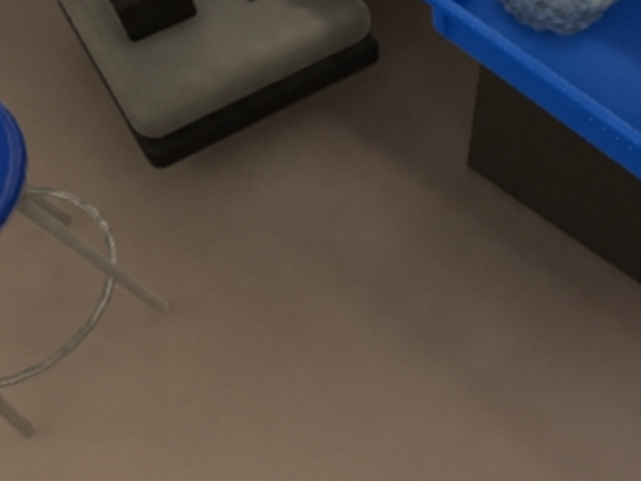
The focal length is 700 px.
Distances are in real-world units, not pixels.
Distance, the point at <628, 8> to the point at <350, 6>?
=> 1.7 ft
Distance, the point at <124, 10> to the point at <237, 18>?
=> 0.6 ft
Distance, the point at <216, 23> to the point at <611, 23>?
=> 2.3 ft
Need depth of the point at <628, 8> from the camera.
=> 2.9 ft
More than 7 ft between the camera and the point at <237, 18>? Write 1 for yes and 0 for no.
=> 0
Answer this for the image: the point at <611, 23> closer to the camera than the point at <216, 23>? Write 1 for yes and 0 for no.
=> 1
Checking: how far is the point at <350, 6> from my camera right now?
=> 4.1 ft
